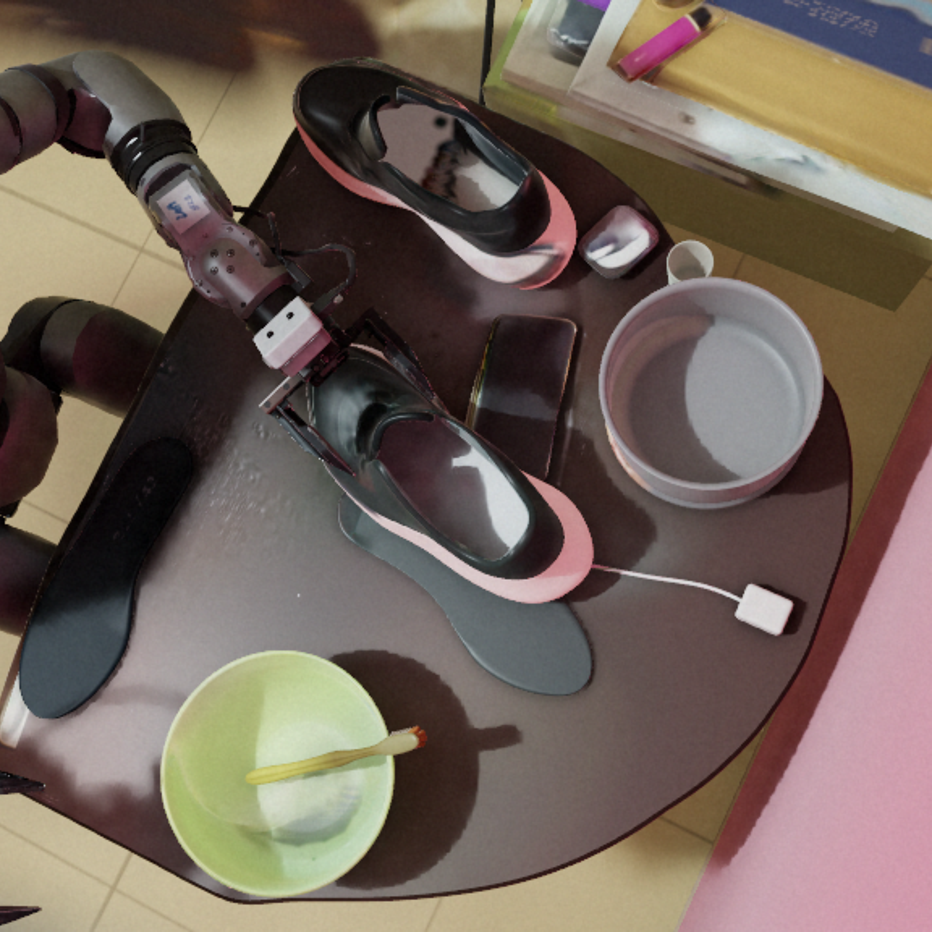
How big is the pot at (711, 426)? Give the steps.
True size ≈ 19.2 cm
Opposite edges: (655, 495), (760, 286)
Size in pixels = sqrt((760 - 655)^2 + (495 - 286)^2) = 234 px
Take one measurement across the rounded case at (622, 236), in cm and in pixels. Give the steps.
True size ≈ 6.2 cm
Opposite edges: (593, 266), (643, 216)
Size in pixels = sqrt((643 - 593)^2 + (266 - 216)^2) = 71 px
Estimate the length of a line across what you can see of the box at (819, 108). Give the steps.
True size ≈ 9.6 cm
Opposite edges: (805, 146), (837, 64)
Size in pixels = sqrt((837 - 805)^2 + (146 - 64)^2) = 88 px
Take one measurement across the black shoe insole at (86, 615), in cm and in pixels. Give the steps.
True size ≈ 26.8 cm
Opposite edges: (36, 716), (175, 438)
Size in pixels = sqrt((175 - 36)^2 + (716 - 438)^2) = 311 px
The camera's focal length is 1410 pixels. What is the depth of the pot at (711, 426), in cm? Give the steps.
Depth = focal length * true size / size in pixels = 1410 * 19.2 / 234 = 115.7 cm
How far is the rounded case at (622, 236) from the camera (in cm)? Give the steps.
Depth = focal length * true size / size in pixels = 1410 * 6.2 / 71 = 123.1 cm
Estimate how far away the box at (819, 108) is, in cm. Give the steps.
Depth = focal length * true size / size in pixels = 1410 * 9.6 / 88 = 153.8 cm
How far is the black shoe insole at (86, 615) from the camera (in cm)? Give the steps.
Depth = focal length * true size / size in pixels = 1410 * 26.8 / 311 = 121.5 cm
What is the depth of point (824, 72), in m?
1.568
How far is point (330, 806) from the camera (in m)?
1.178
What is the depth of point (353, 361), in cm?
118.4
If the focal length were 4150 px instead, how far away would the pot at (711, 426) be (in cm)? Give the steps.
Depth = focal length * true size / size in pixels = 4150 * 19.2 / 234 = 340.5 cm
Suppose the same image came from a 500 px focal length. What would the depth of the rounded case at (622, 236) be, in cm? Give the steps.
Depth = focal length * true size / size in pixels = 500 * 6.2 / 71 = 43.7 cm
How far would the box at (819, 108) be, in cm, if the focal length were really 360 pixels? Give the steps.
Depth = focal length * true size / size in pixels = 360 * 9.6 / 88 = 39.3 cm
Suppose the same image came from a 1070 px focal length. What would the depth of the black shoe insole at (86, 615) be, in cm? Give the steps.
Depth = focal length * true size / size in pixels = 1070 * 26.8 / 311 = 92.2 cm
